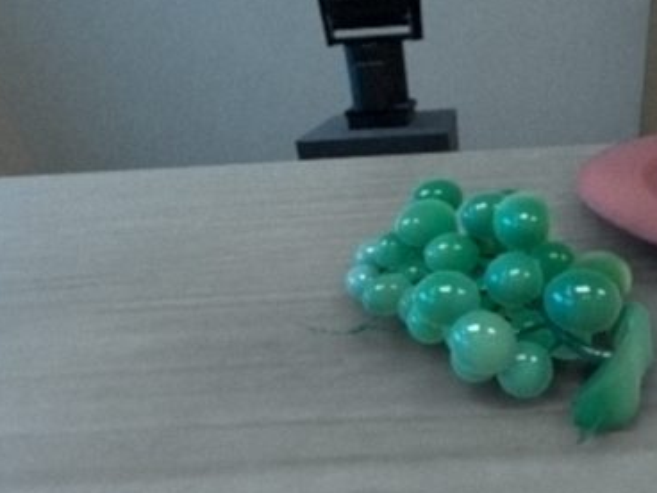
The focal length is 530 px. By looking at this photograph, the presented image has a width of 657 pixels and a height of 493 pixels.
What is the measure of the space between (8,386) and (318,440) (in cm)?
10.6

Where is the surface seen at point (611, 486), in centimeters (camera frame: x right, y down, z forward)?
(6.1, 5.1, 9.3)

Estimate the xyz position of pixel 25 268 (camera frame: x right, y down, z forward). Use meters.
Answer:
(-0.123, 0.014, 0.292)

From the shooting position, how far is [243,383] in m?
0.163

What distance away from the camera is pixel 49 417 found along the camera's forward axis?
169 mm

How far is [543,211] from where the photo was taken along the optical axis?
0.139 meters

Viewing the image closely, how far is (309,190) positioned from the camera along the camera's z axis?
13.76 inches

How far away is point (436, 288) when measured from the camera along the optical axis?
0.451ft

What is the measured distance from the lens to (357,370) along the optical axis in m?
0.155

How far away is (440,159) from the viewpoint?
1.235ft

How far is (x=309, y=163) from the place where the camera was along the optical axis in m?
0.420

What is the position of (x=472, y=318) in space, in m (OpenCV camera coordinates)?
(0.039, 0.018, 0.124)

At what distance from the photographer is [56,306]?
24.3 centimetres
